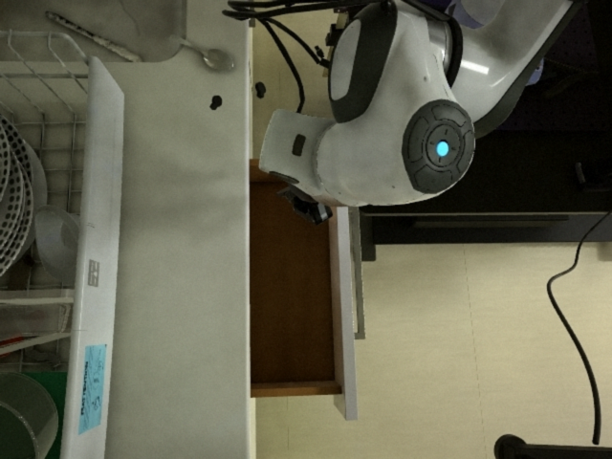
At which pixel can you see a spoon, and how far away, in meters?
(213, 61), 0.755 meters

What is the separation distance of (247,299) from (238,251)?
0.240 ft

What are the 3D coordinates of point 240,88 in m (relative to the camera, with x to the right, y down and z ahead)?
(-0.105, -0.227, 0.751)

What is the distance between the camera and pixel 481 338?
153.1cm

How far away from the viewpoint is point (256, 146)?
5.340ft

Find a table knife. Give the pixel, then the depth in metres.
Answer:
(109, 44), 0.909 metres

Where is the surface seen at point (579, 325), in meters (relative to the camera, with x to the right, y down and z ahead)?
(0.911, 0.321, 1.558)

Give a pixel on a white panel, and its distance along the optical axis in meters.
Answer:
(78, 411), 0.524 meters

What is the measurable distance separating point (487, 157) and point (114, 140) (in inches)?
25.54

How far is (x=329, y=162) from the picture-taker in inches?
17.24

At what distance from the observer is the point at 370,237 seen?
148.9cm

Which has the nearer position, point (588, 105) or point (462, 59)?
point (462, 59)

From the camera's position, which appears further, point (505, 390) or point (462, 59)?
point (505, 390)

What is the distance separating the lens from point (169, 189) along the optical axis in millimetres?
708

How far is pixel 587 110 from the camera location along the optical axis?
897mm

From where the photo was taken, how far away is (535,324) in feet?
5.087

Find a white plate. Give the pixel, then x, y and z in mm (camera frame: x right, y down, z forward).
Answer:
(29,201), at (-368, -38, 621)

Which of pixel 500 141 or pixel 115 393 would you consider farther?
pixel 500 141

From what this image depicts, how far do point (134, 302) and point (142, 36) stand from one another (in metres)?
0.552

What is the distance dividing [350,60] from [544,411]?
4.930 ft

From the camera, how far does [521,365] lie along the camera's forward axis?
151.9cm
